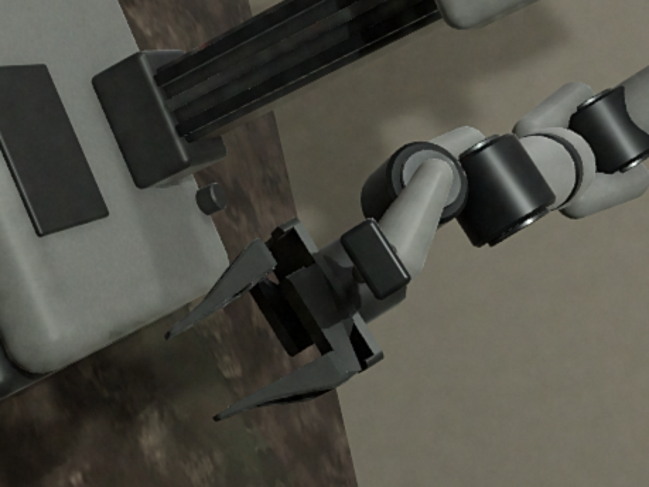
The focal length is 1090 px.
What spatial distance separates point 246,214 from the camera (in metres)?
2.130

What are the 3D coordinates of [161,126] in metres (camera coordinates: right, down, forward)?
(-0.202, -0.145, 1.344)

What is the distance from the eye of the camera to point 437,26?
4.227ft

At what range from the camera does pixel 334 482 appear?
2.042 meters

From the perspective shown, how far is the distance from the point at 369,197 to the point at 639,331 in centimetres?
133.5

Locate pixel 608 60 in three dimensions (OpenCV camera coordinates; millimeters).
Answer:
(525, -343, 2118)

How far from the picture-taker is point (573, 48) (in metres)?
2.158

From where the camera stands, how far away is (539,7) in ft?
7.263

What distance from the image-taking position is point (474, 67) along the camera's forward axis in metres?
2.247

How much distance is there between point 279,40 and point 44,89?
0.928ft

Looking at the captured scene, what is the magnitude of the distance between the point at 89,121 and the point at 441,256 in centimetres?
100.1

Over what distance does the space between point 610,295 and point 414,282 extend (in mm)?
370

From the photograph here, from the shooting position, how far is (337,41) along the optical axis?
1270 mm

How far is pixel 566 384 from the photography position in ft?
6.550

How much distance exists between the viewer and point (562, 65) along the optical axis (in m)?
2.159

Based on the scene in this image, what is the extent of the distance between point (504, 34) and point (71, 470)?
130.1 cm

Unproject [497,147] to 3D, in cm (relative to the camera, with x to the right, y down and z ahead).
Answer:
(11.2, -6.3, 74.0)
